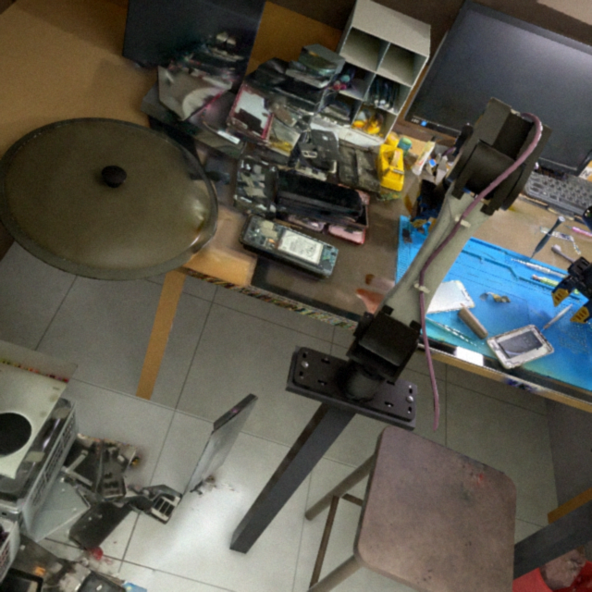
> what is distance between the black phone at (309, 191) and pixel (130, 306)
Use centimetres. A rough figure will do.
88cm
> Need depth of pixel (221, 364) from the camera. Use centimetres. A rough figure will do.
183cm
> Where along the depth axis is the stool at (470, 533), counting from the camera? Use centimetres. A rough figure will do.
118cm
